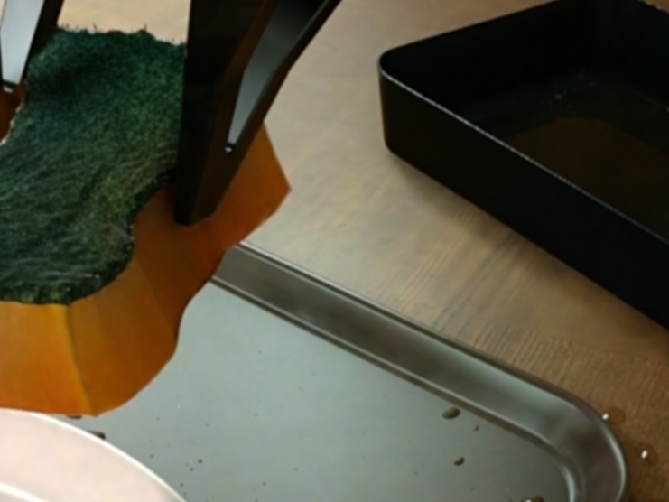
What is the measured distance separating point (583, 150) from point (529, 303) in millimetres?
133

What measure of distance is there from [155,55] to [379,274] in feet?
0.976

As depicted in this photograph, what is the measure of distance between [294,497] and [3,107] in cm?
20.9

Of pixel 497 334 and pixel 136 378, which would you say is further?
pixel 497 334

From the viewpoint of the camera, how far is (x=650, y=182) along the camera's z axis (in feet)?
2.111

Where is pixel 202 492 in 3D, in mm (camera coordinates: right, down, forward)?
(-44, 81, 451)

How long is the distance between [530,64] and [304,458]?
1.075 ft

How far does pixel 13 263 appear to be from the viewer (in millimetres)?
228

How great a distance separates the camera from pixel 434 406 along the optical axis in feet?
1.630

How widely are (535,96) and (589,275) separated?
16.4 centimetres

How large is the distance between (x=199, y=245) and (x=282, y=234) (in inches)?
12.40

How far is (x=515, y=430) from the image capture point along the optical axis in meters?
0.488

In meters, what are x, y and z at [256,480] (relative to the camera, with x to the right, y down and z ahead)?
(-0.027, 0.078, 0.457)

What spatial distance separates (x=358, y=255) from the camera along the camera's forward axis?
0.584 m

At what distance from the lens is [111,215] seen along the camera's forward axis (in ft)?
0.830

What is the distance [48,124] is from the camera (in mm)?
274

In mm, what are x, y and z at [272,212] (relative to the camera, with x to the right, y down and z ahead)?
(-14, -8, 301)

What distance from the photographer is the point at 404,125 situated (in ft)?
2.091

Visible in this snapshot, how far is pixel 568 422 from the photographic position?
18.89 inches
